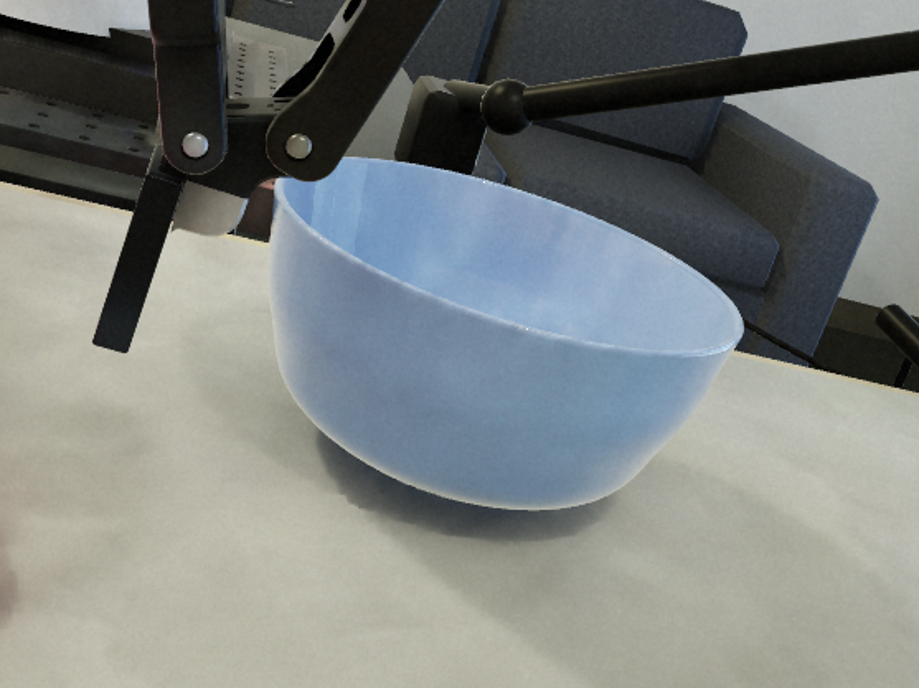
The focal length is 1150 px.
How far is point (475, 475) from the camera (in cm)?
31.1
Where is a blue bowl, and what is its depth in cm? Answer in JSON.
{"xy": [495, 342], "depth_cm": 28.8}
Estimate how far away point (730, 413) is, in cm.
48.7
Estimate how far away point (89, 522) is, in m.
0.28
